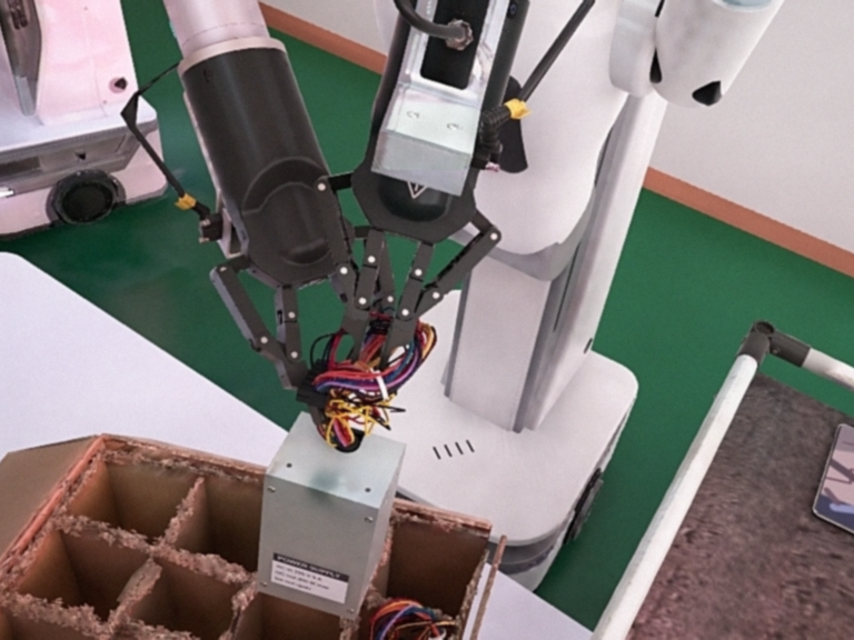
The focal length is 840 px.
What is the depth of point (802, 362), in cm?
111.9
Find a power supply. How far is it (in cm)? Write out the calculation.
Position in the image: (340, 469)
Edges: (283, 440), (400, 470)
Apparent span = √((400 - 283)² + (470 - 440)²) = 121 px
Actual span ≈ 8.6 cm
Depth = focal length × actual span / apparent span = 840 × 8.6 / 121 = 59.7 cm
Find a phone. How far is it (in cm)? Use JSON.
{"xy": [843, 481], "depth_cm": 105.5}
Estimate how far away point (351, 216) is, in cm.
245.5
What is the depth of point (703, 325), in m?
2.415
